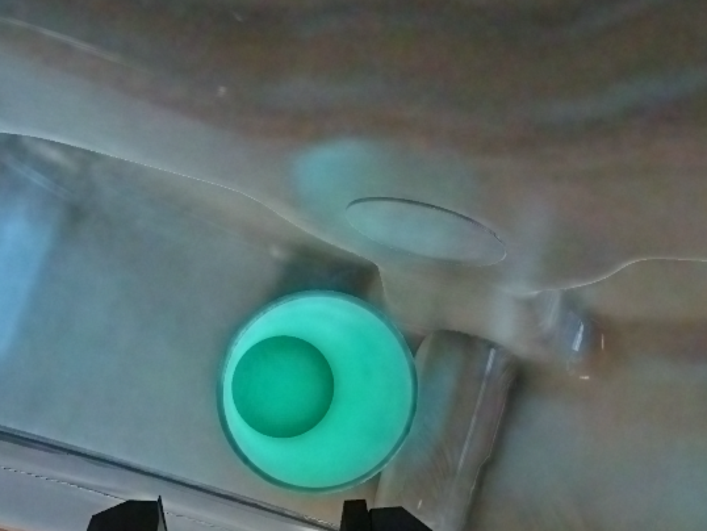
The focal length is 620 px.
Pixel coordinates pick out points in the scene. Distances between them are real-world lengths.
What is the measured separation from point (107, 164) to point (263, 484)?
118 millimetres

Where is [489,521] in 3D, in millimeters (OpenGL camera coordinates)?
(47, -83, -191)

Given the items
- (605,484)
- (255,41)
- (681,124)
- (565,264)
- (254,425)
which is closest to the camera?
(681,124)

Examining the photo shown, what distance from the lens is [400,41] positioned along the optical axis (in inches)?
2.97

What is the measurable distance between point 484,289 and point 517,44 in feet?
0.235

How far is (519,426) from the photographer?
0.650 ft

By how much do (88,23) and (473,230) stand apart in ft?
0.223

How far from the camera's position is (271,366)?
0.675ft

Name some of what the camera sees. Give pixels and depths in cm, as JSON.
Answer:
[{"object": "turquoise cup", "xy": [354, 406], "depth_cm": 18.6}]

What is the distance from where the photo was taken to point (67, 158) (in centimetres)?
16.2

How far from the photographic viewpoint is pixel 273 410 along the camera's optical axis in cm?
20.3

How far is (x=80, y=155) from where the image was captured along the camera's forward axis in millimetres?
164

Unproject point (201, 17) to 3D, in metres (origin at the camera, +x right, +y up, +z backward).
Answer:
(-0.021, 0.036, -0.083)

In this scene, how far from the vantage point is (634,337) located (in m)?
0.182

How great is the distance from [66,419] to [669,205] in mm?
172

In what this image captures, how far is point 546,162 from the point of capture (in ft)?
0.239

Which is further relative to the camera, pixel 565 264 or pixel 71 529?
pixel 71 529

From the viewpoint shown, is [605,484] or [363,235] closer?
[363,235]
